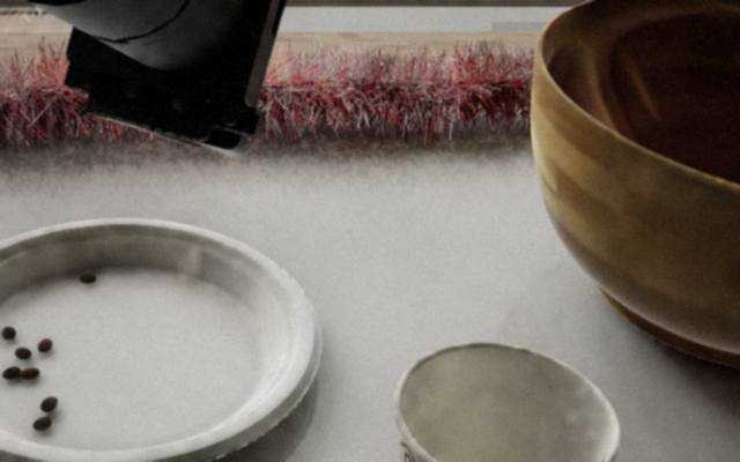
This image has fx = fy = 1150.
Question: How far is the spot at pixel (241, 341) to the spot at pixel (688, 263)?
A: 0.139 m B: 0.250 m C: 0.077 m D: 0.449 m
Answer: B

Question: How far is the spot at pixel (482, 143) to the spot at pixel (384, 342)?
A: 0.274 m B: 0.157 m
Answer: A

Question: How far is the spot at pixel (244, 147) to the spot at pixel (541, 57)?
A: 0.387 m B: 0.270 m
Answer: B

Question: Distance of the spot at pixel (244, 147) from the lens?
A: 0.216 m B: 0.980 m C: 0.102 m D: 0.460 m
Answer: D

Question: the depth at the spot at pixel (482, 143)?
A: 0.898 m B: 1.716 m
Answer: A

Question: Tell me how far into the scene the spot at pixel (541, 57) sits, measured from the camera.
A: 0.674 m B: 2.921 m C: 0.324 m D: 1.403 m
Answer: A

